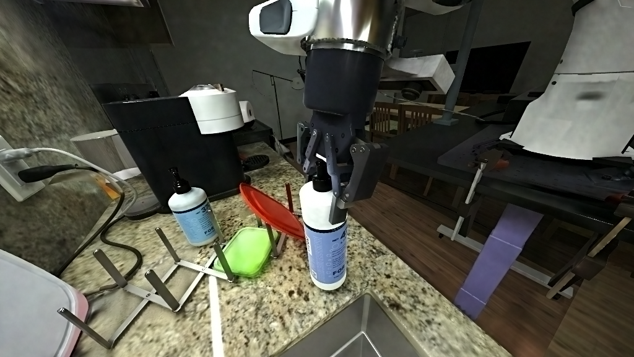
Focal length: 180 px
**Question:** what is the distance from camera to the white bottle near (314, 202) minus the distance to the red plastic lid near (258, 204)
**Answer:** -5.0 inches

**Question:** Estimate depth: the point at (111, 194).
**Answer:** 17.4 inches

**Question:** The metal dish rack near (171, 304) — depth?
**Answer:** 11.2 inches

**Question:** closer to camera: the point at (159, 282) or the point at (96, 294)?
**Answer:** The point at (159, 282)

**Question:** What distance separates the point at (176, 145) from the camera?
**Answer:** 18.8 inches

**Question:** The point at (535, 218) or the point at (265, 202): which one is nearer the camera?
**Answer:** The point at (265, 202)

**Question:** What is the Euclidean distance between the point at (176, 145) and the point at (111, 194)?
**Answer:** 7.1 inches

